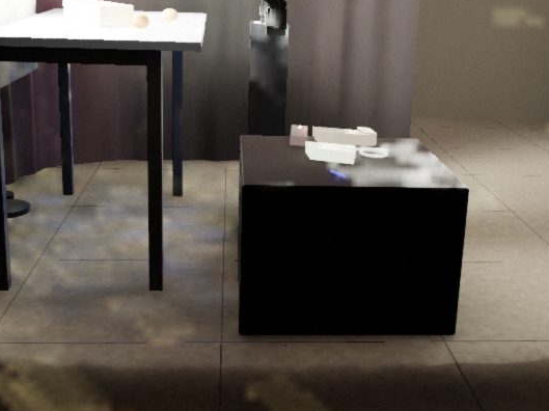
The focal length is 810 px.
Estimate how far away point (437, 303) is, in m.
2.192
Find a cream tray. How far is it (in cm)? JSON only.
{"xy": [89, 14], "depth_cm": 253.1}
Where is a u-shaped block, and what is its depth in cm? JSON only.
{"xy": [371, 139], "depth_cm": 255.7}
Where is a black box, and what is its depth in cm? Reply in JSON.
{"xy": [327, 278], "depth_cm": 214.2}
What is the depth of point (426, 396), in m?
1.900
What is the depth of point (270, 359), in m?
2.046
